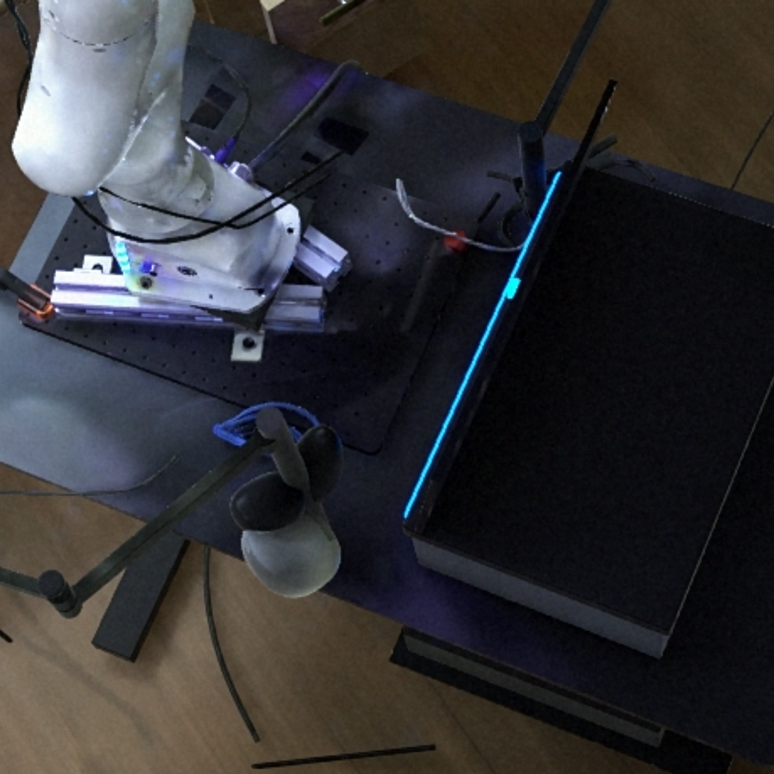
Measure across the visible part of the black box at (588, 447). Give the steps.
Actual size ~ 45.2 cm
Endpoints: (533, 585), (689, 199)
Apparent size = sqrt((689 - 533)**2 + (585 - 199)**2) = 416 px
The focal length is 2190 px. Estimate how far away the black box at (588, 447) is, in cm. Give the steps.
Depth = focal length * actual size / apparent size = 2190 * 45.2 / 416 = 238.0 cm
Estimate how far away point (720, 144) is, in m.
3.27
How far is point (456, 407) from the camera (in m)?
2.27
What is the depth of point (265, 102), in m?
2.61
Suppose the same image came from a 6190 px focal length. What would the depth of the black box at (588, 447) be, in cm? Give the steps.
Depth = focal length * actual size / apparent size = 6190 * 45.2 / 416 = 672.6 cm
